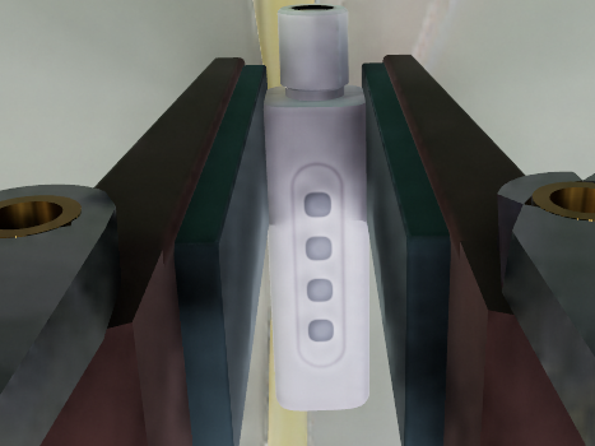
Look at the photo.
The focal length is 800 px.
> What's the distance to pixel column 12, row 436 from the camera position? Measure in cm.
3
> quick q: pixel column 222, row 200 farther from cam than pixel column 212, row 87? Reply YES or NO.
NO.
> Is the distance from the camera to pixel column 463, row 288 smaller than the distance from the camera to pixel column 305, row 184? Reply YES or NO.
YES.
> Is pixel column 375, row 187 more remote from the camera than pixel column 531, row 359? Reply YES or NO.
YES.
